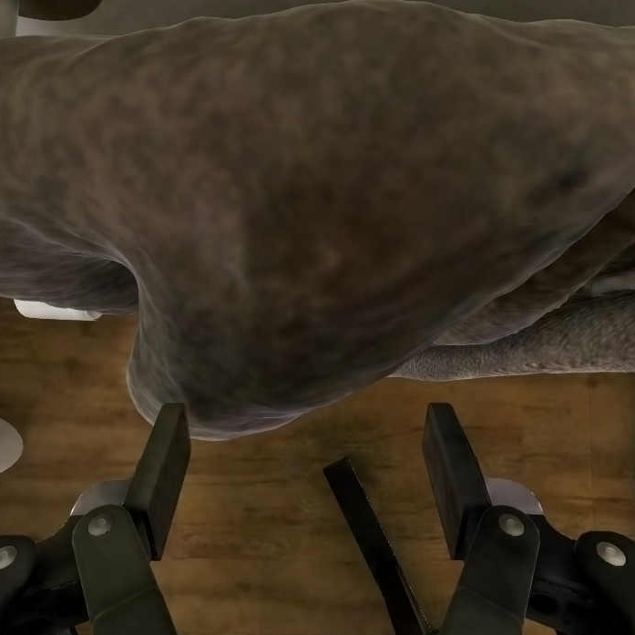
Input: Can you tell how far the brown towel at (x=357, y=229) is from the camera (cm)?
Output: Somewhere near 8.3cm.
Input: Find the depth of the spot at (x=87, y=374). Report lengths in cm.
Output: Its depth is about 121.8cm.
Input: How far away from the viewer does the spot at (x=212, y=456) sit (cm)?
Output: It's roughly 123.5cm from the lens.
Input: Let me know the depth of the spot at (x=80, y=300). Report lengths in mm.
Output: The spot at (x=80, y=300) sits about 225mm away.
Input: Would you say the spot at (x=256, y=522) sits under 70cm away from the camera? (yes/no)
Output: No
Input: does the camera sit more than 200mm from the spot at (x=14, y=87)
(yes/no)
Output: No
